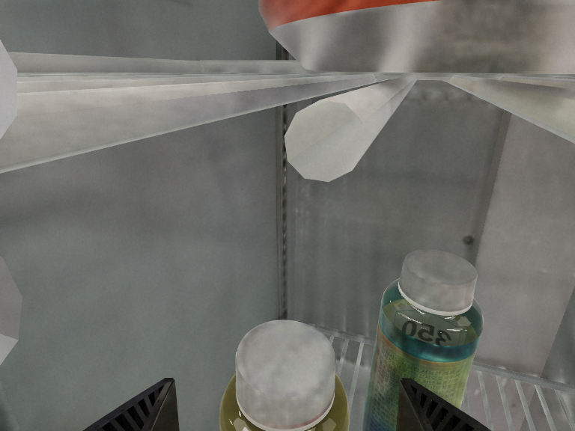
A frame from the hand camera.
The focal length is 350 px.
In this image, the depth of the surface at (267, 324) is roughly 0.149 m.
From the viewpoint of this photo, the surface at (288, 327) is 0.147 m away.
The range from the camera to the surface at (377, 340) is 0.218 m.
As the crow flies, the surface at (324, 380) to the surface at (409, 426) is 0.034 m.
The range from the camera to the surface at (338, 47) is 0.039 m.
The scene depth at the surface at (324, 380) is 0.123 m.
The surface at (409, 426) has a depth from the camera of 0.097 m.
